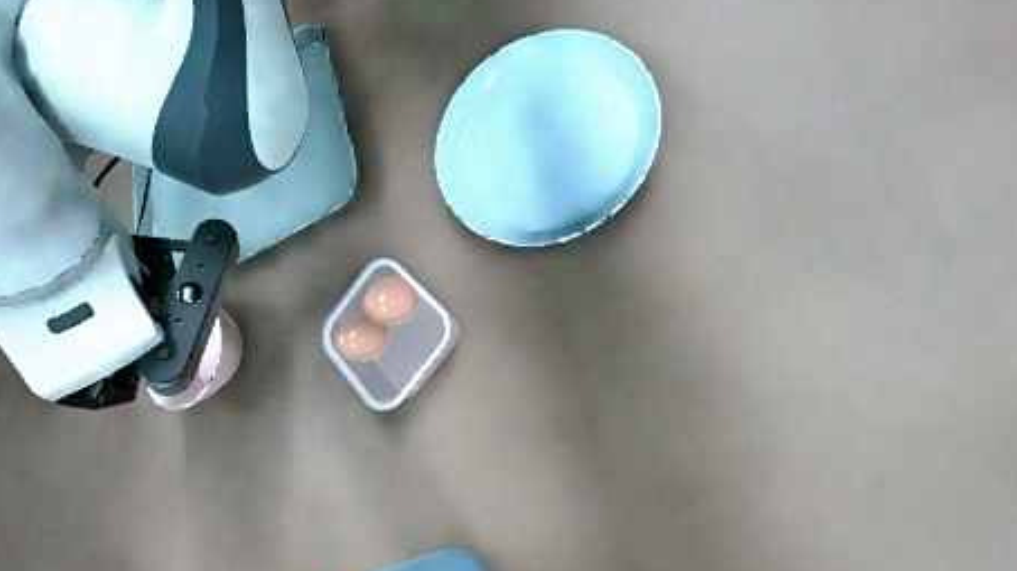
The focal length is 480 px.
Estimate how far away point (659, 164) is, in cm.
37.1
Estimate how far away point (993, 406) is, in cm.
26.4
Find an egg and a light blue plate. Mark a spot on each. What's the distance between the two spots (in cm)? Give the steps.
Egg: at (355, 343), depth ≈ 40.0 cm
Light blue plate: at (588, 133), depth ≈ 39.2 cm
Offset in the image plane ≈ 25.7 cm
Depth offset = 40.0 - 39.2 = 0.8 cm
Straight-line distance = sqrt(offset in the image plane^2 + depth offset^2) = sqrt(25.7^2 + 0.8^2) = 25.7 cm
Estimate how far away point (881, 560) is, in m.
0.27
